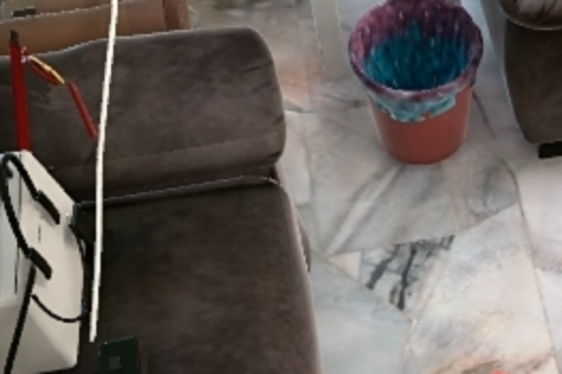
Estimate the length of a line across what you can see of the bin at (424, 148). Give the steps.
Physical size ≈ 20.0 cm
Edges: (376, 128), (467, 121)
Size in the image = √((467 - 376)² + (128 - 121)²) = 91 px
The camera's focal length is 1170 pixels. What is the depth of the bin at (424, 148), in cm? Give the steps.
Distance = focal length · physical size / size in the image = 1170 · 20.0 / 91 = 257.1 cm
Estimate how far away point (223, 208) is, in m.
2.02
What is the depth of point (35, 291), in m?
1.76
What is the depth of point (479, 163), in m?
2.62
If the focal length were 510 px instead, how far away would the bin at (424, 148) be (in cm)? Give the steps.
Distance = focal length · physical size / size in the image = 510 · 20.0 / 91 = 112.1 cm
